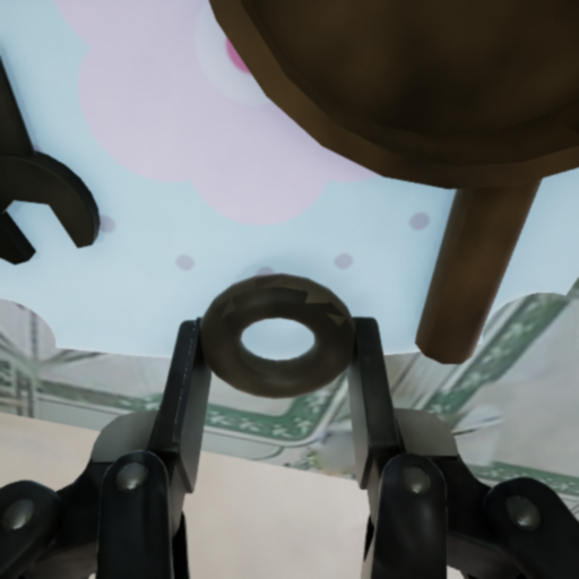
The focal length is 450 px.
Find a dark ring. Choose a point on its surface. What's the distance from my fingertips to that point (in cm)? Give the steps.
Where the fingertips would meet: pixel (278, 337), depth ≈ 12.5 cm
Dark ring: pixel (226, 322), depth ≈ 10.6 cm
Ahead = object depth − fingertip depth = 10.6 − 12.5 = -1.9 cm
Right of the fingertips ≈ -1.2 cm
Down from the fingertips ≈ -0.5 cm
Total distance = √(ahead² + right² + down²) = √((-1.9)² + (-1.2)² + (-0.5)²) = 2.3 cm
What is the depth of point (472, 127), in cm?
10.5
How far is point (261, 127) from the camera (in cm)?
10.8
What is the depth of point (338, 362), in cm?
11.4
